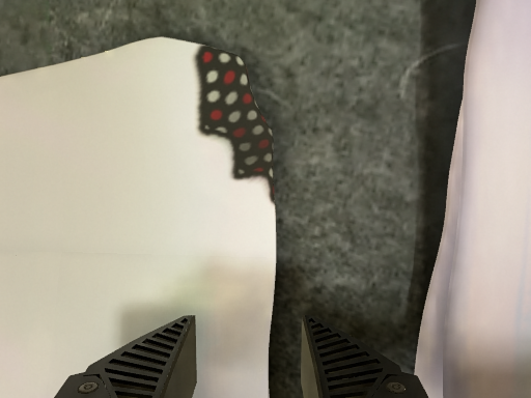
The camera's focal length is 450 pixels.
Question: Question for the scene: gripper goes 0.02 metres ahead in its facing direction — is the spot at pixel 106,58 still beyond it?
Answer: yes

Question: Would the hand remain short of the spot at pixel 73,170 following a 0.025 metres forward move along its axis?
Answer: yes

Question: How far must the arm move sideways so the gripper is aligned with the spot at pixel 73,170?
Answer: 0.080 metres left

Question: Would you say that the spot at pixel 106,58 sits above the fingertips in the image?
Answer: yes

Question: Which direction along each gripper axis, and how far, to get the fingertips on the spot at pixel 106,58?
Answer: 0.062 metres left, then 0.113 metres up, then 0.039 metres forward

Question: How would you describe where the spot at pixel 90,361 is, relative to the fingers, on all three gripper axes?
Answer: 0.069 metres left, then 0.016 metres down, then 0.020 metres forward

